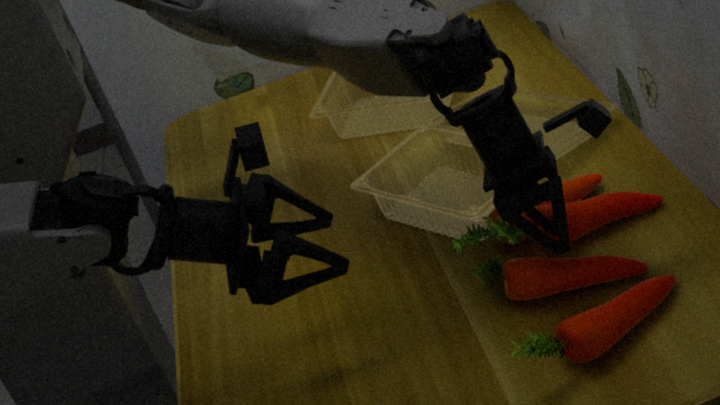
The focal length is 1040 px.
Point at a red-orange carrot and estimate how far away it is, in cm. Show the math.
Location: (545, 276)
Opposite edges: (474, 277), (622, 278)
Span in the image = √((622 - 474)² + (278 - 277)²) = 148 px
Real span ≈ 14.9 cm
Depth = focal length × real span / span in the image = 1040 × 14.9 / 148 = 104.7 cm
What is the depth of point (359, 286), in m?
1.158
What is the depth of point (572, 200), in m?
1.170
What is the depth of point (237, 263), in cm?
90.6
